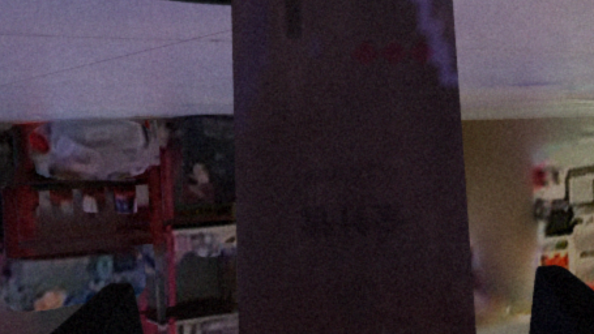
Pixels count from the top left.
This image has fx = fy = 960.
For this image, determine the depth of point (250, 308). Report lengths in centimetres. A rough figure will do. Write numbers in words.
Thirteen centimetres

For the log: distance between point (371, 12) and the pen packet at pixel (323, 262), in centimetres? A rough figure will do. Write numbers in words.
Four centimetres

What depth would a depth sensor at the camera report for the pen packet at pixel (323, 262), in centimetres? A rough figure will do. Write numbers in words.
Thirteen centimetres

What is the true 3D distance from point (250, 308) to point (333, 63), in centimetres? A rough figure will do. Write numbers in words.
Four centimetres

